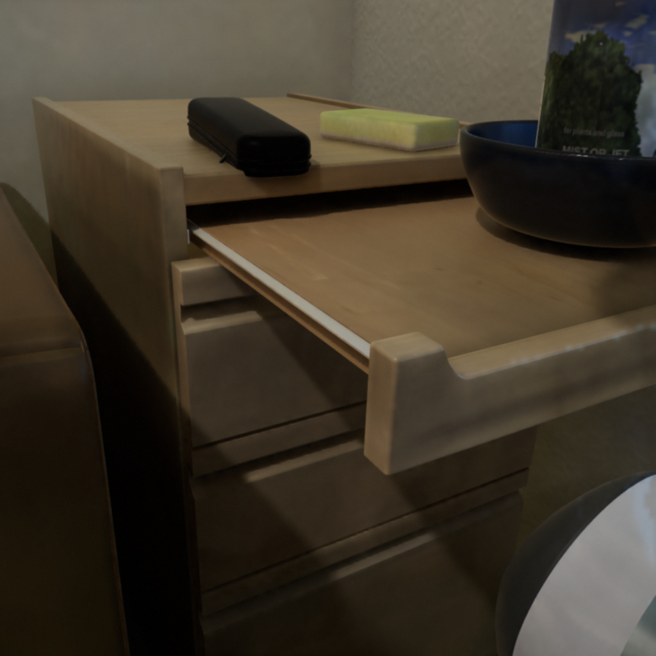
Query: The dark blue bowl at [566, 204] vs the black elongated case at [265, 148], which is nearer the lens?
Result: dark blue bowl
Query: Tell me: the surface at [543, 253] or the surface at [367, 183], which is nearer the camera?
Result: surface at [543, 253]
Query: Which sits in front relative to the camera, the surface at [612, 68] or the surface at [567, 320]?
Result: surface at [567, 320]
Query: Tell me the distance from the viewpoint to the surface at [442, 211]. In cm, please. Number only.
Result: 53.8
Query: Depth reading at the surface at [234, 424], in cm? Number only.
Result: 51.4
Query: How far away does the surface at [67, 554] sit from the point where this was shot, in cm? Number only.
Result: 32.2
Query: How much is the distance from the black elongated case at [265, 148] to the dark blue bowl at [566, 204], in cm? Number only.
Result: 20.1
